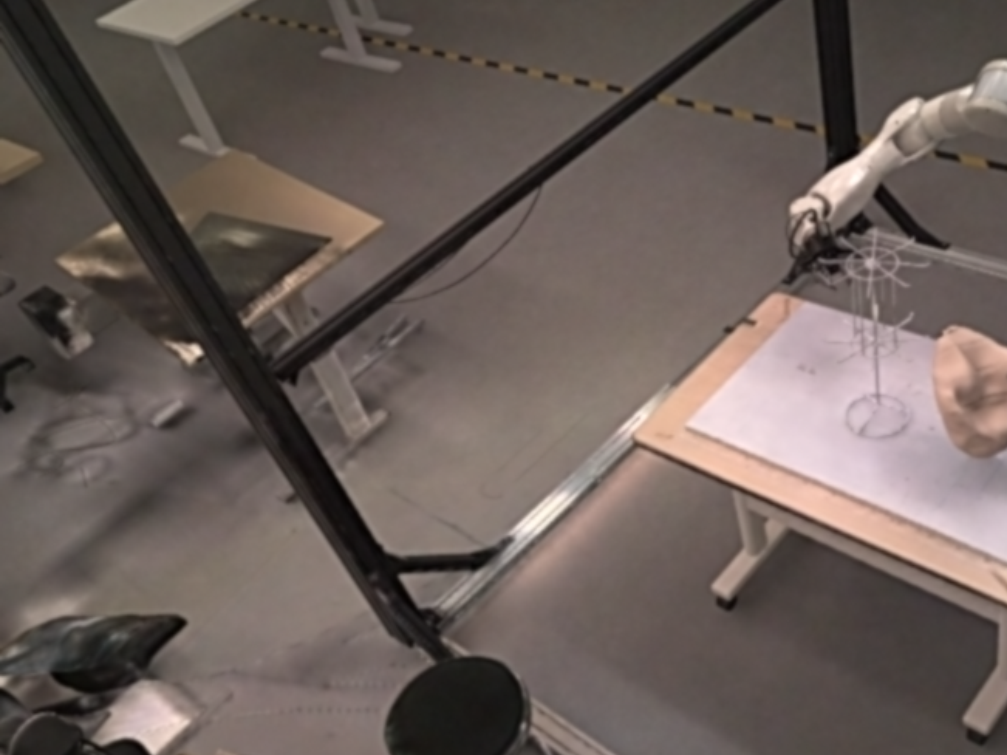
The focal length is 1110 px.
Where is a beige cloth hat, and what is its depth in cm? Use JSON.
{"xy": [976, 361], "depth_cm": 216.1}
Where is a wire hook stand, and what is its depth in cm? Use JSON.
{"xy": [876, 265], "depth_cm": 217.9}
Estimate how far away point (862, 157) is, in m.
2.512
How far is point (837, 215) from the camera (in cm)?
250.8
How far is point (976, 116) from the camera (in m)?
2.222
